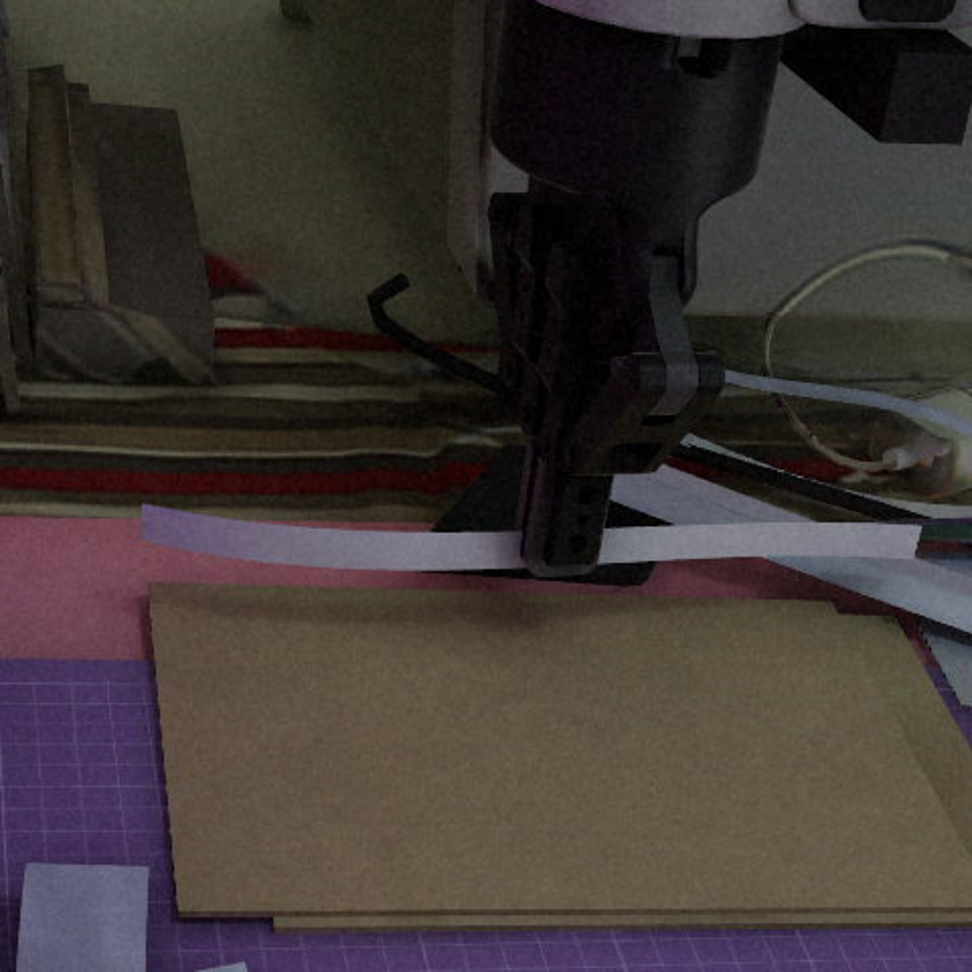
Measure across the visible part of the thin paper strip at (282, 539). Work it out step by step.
Physical span ≈ 10.9 cm
Endpoints: (142, 529), (520, 556)
Span in pixels = sqrt((520 - 142)^2 + (556 - 529)^2) = 379 px
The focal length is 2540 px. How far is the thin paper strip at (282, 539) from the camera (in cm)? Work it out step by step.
Depth = focal length * physical span / span in pixels = 2540 * 10.9 / 379 = 73.1 cm
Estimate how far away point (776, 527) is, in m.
0.775
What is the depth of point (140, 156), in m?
1.020
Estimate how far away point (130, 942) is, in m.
0.604
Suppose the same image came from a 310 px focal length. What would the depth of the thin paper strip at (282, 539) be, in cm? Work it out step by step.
Depth = focal length * physical span / span in pixels = 310 * 10.9 / 379 = 8.9 cm
